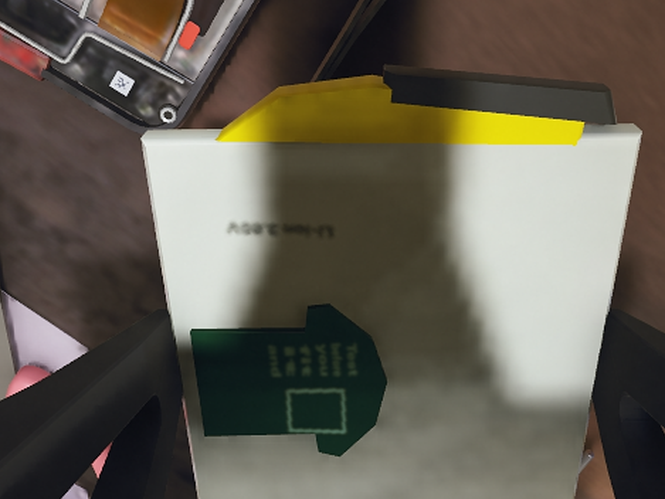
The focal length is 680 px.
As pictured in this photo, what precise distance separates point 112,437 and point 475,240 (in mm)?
57

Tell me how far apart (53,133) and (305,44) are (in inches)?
2.41

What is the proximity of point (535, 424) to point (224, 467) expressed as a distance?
0.056 meters

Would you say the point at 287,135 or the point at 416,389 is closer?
the point at 287,135

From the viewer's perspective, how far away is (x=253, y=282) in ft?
0.349

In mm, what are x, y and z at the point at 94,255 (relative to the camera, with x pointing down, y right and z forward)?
(2, -59, 173)

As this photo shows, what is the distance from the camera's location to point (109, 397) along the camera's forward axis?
0.087 m

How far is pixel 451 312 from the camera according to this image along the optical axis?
108mm

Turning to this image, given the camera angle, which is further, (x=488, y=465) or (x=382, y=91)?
(x=488, y=465)

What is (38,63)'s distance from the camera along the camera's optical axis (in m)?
0.137

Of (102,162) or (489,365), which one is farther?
(102,162)

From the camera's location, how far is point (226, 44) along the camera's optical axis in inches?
5.30

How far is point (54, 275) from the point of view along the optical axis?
0.579 ft

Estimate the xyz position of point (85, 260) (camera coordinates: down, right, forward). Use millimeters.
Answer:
(3, -61, 174)

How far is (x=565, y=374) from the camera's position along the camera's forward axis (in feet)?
0.370

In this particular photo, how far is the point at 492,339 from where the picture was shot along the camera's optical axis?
0.110 m

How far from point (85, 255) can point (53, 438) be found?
10.7 centimetres

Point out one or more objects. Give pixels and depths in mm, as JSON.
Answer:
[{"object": "metal tweezers", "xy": [341, 46], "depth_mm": 138}, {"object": "white rectangular box", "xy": [379, 312], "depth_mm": 108}]
